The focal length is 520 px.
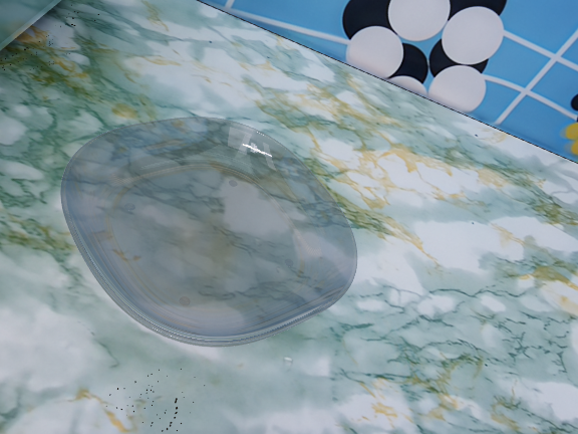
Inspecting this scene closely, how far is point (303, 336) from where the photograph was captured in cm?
26.3

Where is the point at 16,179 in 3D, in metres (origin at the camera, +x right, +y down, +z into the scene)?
(-0.137, -0.019, 0.266)

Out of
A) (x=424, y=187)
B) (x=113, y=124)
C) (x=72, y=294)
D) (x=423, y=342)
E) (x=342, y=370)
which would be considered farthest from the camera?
(x=424, y=187)

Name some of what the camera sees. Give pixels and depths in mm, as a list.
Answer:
- clear grey plate [233,222]: 292 mm

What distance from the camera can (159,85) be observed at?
0.356m

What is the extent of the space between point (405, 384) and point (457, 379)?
34mm

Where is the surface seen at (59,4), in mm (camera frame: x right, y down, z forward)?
(-163, -152, 377)

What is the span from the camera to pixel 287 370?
0.813 feet

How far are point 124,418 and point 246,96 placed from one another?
244mm

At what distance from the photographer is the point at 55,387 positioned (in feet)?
0.682

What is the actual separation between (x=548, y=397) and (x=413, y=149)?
8.09 inches

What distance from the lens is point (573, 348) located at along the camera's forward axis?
328mm

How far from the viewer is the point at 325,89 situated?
1.407 feet

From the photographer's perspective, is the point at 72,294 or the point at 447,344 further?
the point at 447,344

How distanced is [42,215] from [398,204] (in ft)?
0.732

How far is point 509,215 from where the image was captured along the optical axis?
1.319 feet

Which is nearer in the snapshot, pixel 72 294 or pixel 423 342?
pixel 72 294

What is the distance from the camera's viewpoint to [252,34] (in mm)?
446
